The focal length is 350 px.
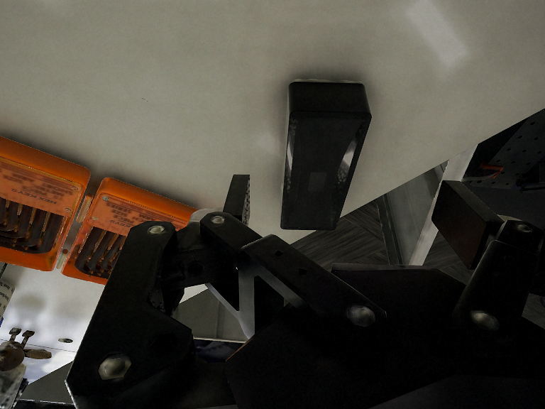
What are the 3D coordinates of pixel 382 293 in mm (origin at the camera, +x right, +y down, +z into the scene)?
(28, 23, 89)

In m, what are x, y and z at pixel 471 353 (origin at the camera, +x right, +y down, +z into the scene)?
(0.042, 0.032, 0.074)

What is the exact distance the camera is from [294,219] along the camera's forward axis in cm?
27.7

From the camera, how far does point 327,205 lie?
26.3 cm

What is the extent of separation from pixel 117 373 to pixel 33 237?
0.34m

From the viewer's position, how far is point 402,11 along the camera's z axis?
0.586ft

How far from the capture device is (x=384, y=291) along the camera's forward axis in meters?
0.09

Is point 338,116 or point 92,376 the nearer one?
point 92,376

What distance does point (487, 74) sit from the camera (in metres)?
0.21

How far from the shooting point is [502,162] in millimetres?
554

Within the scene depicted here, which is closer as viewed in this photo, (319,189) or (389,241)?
(319,189)

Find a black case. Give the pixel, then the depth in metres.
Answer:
[316, 140], 0.210 metres

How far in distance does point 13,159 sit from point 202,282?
0.693 feet

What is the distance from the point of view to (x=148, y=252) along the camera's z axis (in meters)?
0.10

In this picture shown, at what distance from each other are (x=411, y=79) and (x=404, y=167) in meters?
0.08

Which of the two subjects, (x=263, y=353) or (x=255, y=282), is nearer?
(x=263, y=353)

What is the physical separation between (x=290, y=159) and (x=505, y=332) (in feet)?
0.54

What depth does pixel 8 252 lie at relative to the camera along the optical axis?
0.38m
